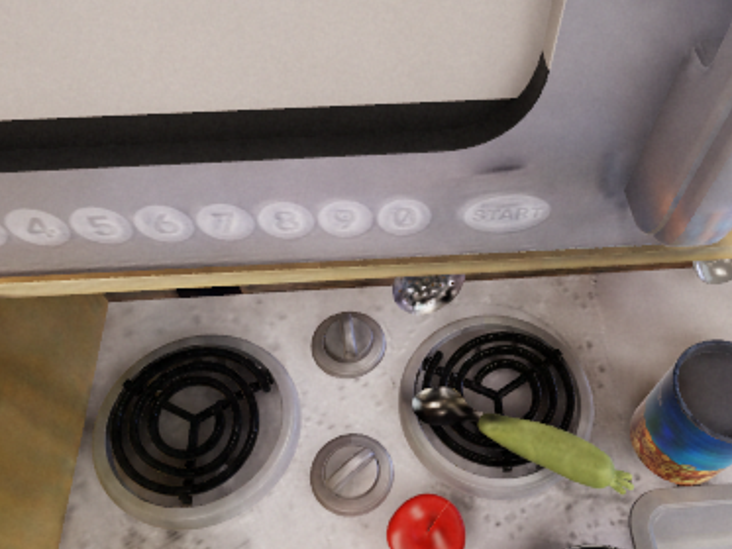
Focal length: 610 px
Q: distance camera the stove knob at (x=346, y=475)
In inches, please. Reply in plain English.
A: The z-distance from the camera to the stove knob at (x=346, y=475) is 14.5 inches.
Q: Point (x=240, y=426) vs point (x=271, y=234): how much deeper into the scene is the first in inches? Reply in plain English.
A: Point (x=240, y=426) is more remote from the camera than point (x=271, y=234) by 8.6 inches.
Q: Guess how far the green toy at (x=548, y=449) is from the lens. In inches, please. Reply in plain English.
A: The green toy at (x=548, y=449) sits 14.0 inches from the camera.
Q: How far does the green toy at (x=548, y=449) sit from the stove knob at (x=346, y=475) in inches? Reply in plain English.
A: Measured in 3D, the distance from the stove knob at (x=346, y=475) to the green toy at (x=548, y=449) is 4.9 inches.
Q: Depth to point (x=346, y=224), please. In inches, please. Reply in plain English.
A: The distance from the camera to point (x=346, y=224) is 6.9 inches.
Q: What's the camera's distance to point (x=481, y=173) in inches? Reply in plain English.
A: Looking through the camera, point (x=481, y=173) is about 6.3 inches away.
